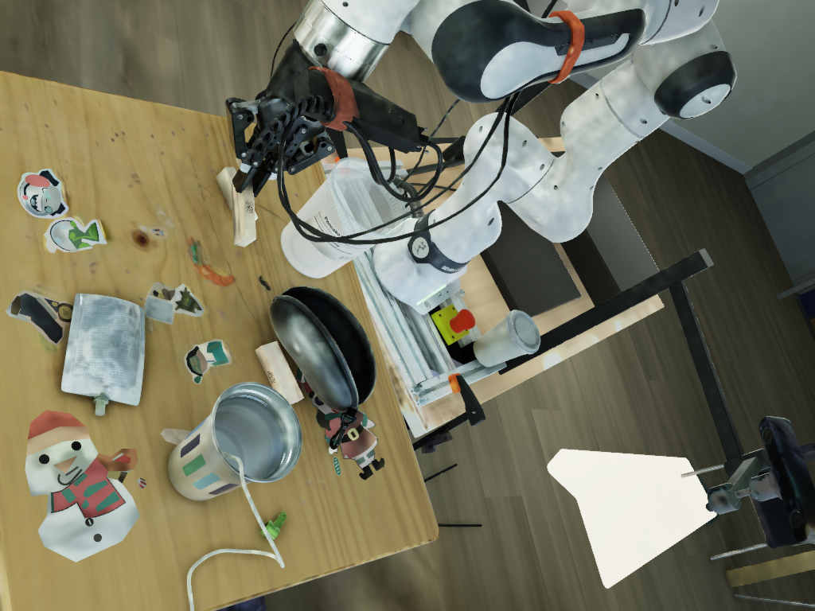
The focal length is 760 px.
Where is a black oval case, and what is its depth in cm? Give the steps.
Location: (314, 319)
Edge pixels: (298, 286), (357, 409)
Span in pixels = √((357 - 298)² + (409 - 286)²) = 136 px
Physical span ≈ 16.7 cm
Depth = focal length × physical span / span in pixels = 760 × 16.7 / 136 = 93.3 cm
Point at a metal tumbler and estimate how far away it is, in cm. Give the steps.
Location: (251, 437)
Edge pixels: (197, 500), (285, 398)
Span in pixels = √((285 - 197)² + (500 - 398)²) = 135 px
Physical span ≈ 13.5 cm
Depth = focal length × physical span / span in pixels = 760 × 13.5 / 135 = 76.0 cm
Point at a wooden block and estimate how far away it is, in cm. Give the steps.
Location: (248, 231)
Edge pixels: (242, 190), (245, 246)
Span in pixels = √((245 - 242)² + (246 - 190)²) = 56 px
Physical span ≈ 6.1 cm
Depth = focal length × physical span / span in pixels = 760 × 6.1 / 56 = 82.8 cm
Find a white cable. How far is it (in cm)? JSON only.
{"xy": [258, 517], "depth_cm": 66.0}
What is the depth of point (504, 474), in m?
2.548
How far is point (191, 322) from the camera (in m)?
0.855
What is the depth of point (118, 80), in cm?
220.1
